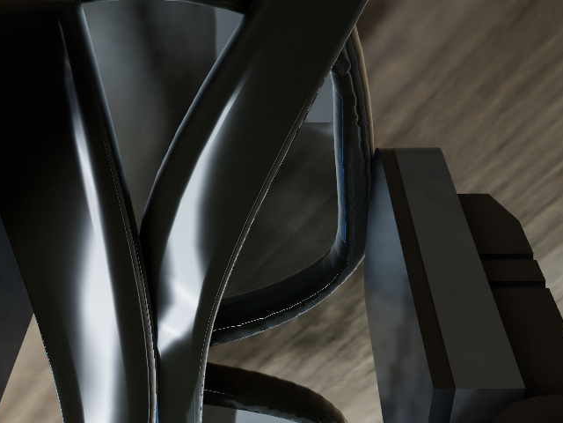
Q: Is the point at (108,172) or is the point at (543,28) the farther one from the camera?
A: the point at (543,28)
Q: From the camera's viewpoint, is the point at (179,358) closer in than the point at (58,122)?
A: nope
Q: From the camera's point of view, is the point at (147,365) or the point at (483,181) farther away?
A: the point at (483,181)
